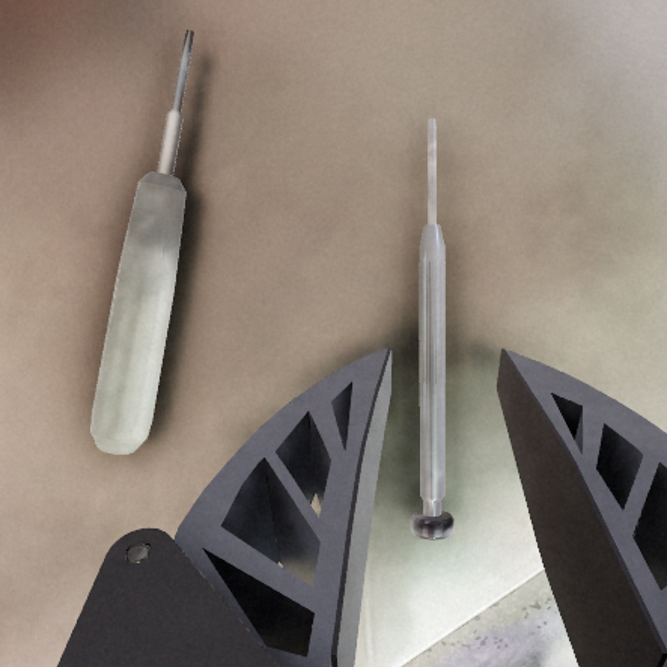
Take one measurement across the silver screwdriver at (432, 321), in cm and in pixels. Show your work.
Actual span ≈ 9.9 cm
Opposite edges: (432, 118), (432, 540)
Span in pixels = 540 - 118 = 422 px
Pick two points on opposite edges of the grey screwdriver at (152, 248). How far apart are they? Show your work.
Actual span ≈ 9.9 cm
Opposite edges: (115, 454), (192, 30)
Span in pixels = √((192 - 115)² + (454 - 30)²) = 431 px
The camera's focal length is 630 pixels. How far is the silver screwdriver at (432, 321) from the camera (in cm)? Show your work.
Depth = focal length × actual span / span in pixels = 630 × 9.9 / 422 = 14.8 cm
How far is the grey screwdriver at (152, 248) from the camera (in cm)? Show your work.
Depth = focal length × actual span / span in pixels = 630 × 9.9 / 431 = 14.5 cm
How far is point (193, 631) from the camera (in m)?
0.06
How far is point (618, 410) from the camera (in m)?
0.10
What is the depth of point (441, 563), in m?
0.16
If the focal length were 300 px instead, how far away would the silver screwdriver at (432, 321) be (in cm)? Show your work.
Depth = focal length × actual span / span in pixels = 300 × 9.9 / 422 = 7.0 cm
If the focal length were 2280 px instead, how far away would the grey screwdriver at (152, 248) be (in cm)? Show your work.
Depth = focal length × actual span / span in pixels = 2280 × 9.9 / 431 = 52.4 cm
